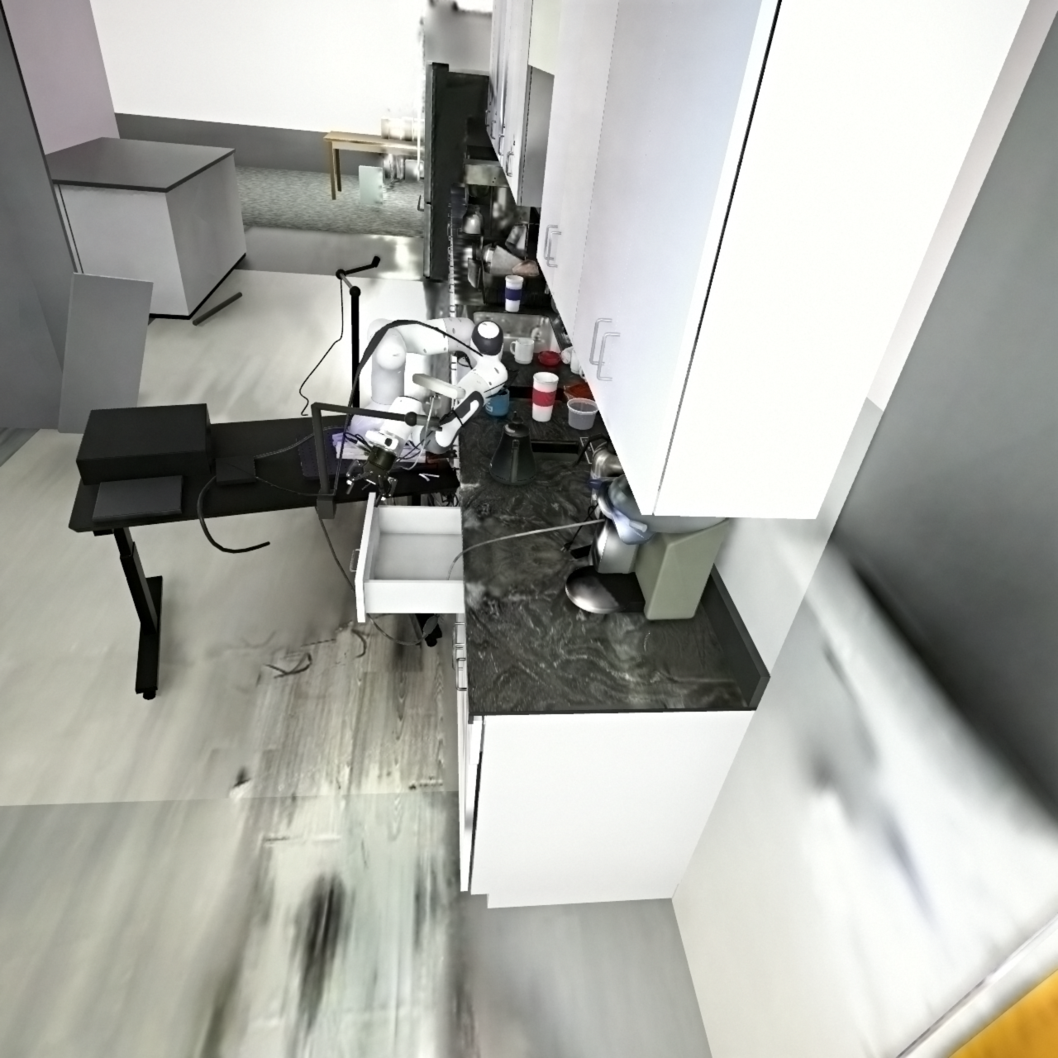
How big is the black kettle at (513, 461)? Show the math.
Physical size ≈ 15.3 cm
Endpoints: (512, 485), (515, 436)
Apparent size = √((515 - 512)² + (485 - 436)²) = 49 px
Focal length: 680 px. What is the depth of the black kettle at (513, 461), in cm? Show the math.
Depth = focal length × physical size / apparent size = 680 × 15.3 / 49 = 212.3 cm
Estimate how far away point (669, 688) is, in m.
1.500
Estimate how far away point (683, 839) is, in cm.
178.2
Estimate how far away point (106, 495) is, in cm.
204.1
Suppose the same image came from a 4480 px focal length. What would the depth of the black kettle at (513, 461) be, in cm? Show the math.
Depth = focal length × physical size / apparent size = 4480 × 15.3 / 49 = 1398.9 cm
